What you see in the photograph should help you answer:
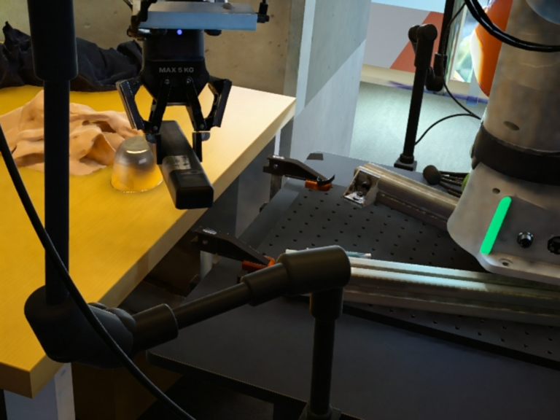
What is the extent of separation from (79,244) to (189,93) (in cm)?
24.6

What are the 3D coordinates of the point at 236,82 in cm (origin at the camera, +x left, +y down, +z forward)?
(9.1, -26.8, 153.6)

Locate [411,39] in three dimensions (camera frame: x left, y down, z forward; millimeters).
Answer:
(-210, -272, 1165)

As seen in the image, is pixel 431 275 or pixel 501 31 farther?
pixel 431 275

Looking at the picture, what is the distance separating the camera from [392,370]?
0.779 m

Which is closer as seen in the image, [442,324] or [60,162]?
[60,162]

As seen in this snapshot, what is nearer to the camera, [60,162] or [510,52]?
[60,162]

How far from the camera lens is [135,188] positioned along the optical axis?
1078mm

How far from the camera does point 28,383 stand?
0.738m

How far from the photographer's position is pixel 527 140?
0.794 meters

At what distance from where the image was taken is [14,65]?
1400 millimetres

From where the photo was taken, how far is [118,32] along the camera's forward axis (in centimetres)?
157.0

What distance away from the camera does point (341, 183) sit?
116.9 cm

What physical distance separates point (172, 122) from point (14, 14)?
0.852m

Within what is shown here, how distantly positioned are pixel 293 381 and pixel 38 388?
0.263m

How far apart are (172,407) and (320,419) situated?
0.327 meters

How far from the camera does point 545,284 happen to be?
856mm
